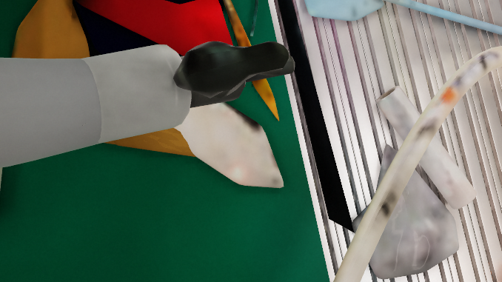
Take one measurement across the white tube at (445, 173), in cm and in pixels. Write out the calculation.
True span ≈ 4.8 cm
Edge pixels: (433, 182), (457, 165)
Span in the image = √((457 - 433)² + (182 - 165)²) = 29 px
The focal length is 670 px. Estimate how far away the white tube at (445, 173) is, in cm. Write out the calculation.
Distance from the camera = focal length × true span / span in the image = 670 × 4.8 / 29 = 110.9 cm
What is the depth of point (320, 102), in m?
1.12
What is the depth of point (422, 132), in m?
1.01
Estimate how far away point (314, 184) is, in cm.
109.1
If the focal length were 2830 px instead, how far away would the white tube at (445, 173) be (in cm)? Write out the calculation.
Distance from the camera = focal length × true span / span in the image = 2830 × 4.8 / 29 = 468.4 cm
